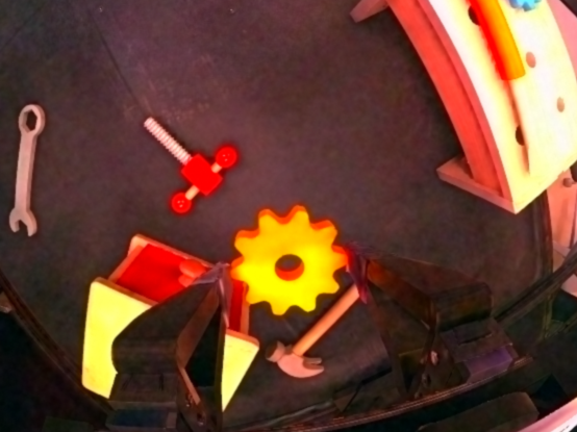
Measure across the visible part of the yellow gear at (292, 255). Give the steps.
Actual size ≈ 5.2 cm
Edge pixels: (244, 293), (333, 224)
Size in the image = √((333 - 244)² + (293 - 224)²) = 113 px
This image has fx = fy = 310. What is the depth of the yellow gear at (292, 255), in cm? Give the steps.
Distance from the camera = focal length × actual size / size in the image = 310 × 5.2 / 113 = 14.3 cm
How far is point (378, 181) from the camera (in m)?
0.319
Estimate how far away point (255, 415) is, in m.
0.425
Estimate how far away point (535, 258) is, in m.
0.372
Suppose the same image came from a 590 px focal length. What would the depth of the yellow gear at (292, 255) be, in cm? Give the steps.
Distance from the camera = focal length × actual size / size in the image = 590 × 5.2 / 113 = 27.2 cm
